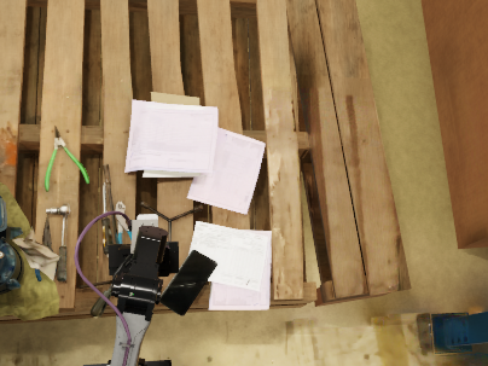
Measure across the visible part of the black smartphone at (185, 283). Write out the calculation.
Real size ≈ 16.2 cm
Opposite edges: (169, 309), (205, 256)
Size in pixels = √((205 - 169)² + (309 - 256)²) = 64 px
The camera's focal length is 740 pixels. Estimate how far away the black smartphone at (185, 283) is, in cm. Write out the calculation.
Distance from the camera = focal length × real size / size in pixels = 740 × 16.2 / 64 = 187.3 cm
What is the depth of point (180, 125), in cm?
198.6
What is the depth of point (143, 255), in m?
1.391
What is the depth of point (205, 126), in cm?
201.3
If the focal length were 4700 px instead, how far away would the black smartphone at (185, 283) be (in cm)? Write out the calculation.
Distance from the camera = focal length × real size / size in pixels = 4700 × 16.2 / 64 = 1189.7 cm
